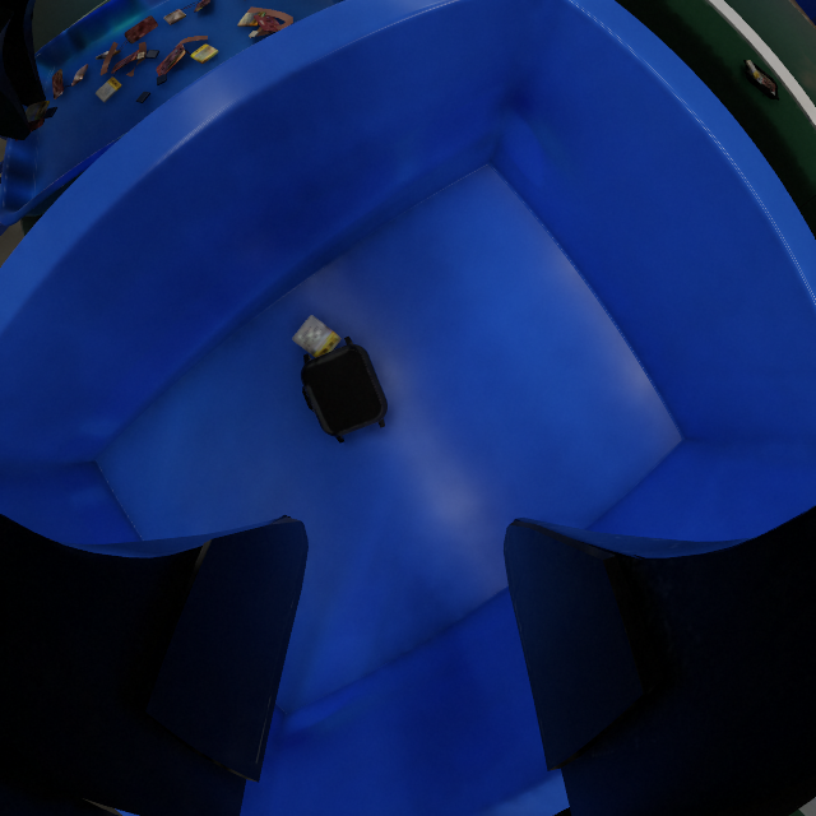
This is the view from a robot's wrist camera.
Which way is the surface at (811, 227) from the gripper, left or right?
right

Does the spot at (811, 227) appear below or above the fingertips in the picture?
above

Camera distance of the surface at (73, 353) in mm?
142 millimeters

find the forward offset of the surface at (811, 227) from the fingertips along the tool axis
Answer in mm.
211 millimeters

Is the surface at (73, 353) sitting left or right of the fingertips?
left

